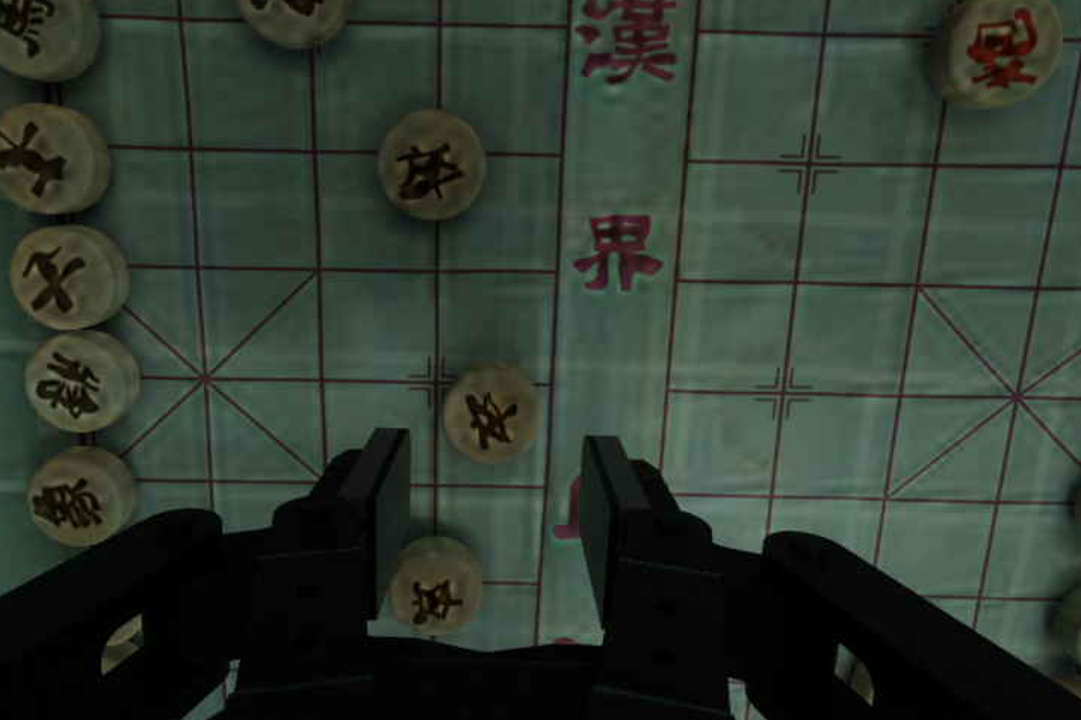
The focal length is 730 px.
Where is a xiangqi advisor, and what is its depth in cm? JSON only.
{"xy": [76, 276], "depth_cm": 17.3}
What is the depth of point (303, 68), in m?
0.173
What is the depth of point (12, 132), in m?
0.166
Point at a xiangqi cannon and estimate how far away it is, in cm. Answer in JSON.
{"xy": [291, 8], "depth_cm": 15.9}
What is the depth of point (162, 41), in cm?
17.2
